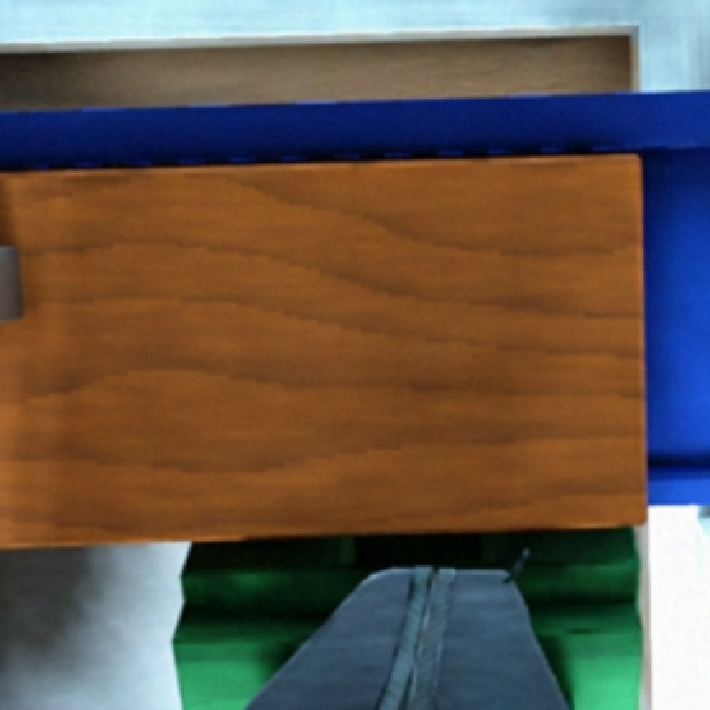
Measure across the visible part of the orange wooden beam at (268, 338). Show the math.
Physical span ≈ 2.6 cm
Edge pixels: (263, 164), (274, 538)
Span in pixels = √((274 - 263)² + (538 - 164)²) = 374 px
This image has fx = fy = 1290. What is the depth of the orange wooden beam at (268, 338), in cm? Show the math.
Distance = focal length × physical span / span in pixels = 1290 × 2.6 / 374 = 9.0 cm
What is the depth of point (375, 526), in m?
0.090
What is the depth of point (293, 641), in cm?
9.2
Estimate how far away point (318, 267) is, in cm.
8.8
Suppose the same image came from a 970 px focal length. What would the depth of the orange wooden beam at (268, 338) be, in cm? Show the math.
Distance = focal length × physical span / span in pixels = 970 × 2.6 / 374 = 6.7 cm
